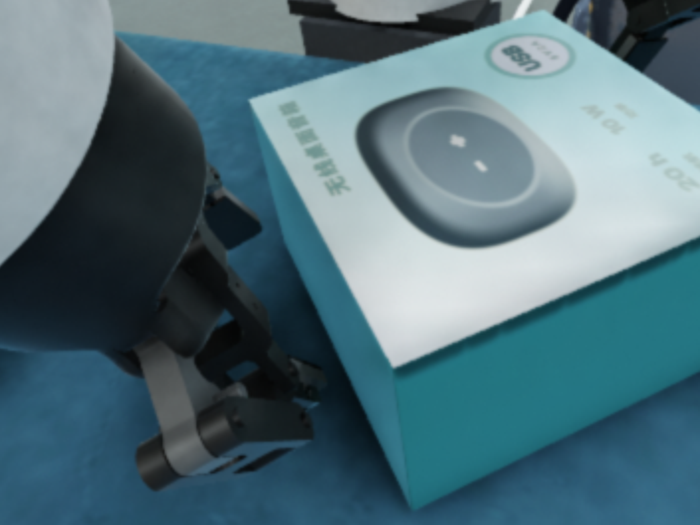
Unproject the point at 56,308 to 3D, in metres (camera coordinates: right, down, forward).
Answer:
(-0.058, 0.008, 0.136)

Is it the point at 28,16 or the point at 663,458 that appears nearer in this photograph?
the point at 28,16

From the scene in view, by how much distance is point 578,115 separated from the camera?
10.26 inches

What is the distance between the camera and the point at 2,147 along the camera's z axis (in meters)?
0.10

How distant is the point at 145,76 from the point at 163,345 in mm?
67

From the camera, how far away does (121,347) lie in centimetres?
16.4

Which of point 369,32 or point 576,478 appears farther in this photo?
point 369,32

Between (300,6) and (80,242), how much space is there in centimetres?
48.1

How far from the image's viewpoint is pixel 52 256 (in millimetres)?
124

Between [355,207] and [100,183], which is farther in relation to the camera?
[355,207]

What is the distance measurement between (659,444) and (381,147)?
0.529 ft

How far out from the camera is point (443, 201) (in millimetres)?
237

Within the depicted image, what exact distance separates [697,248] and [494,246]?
67 mm

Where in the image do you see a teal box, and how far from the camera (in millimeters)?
(482, 240), 221 millimeters

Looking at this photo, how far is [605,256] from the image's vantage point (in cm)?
21.0

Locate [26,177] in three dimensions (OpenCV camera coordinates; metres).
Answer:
(-0.049, -0.013, 0.103)

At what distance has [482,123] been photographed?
265 mm

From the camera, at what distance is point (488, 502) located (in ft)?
0.86
